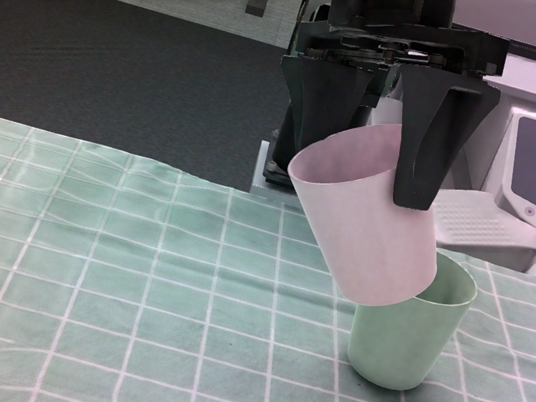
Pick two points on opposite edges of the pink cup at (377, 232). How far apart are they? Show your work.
Real span ≈ 10.4 cm
Endpoints: (338, 132), (404, 300)
Span in the image = √((404 - 338)² + (300 - 132)²) = 180 px
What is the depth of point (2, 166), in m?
0.859
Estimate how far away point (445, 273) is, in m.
0.727
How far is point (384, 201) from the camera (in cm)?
53.3
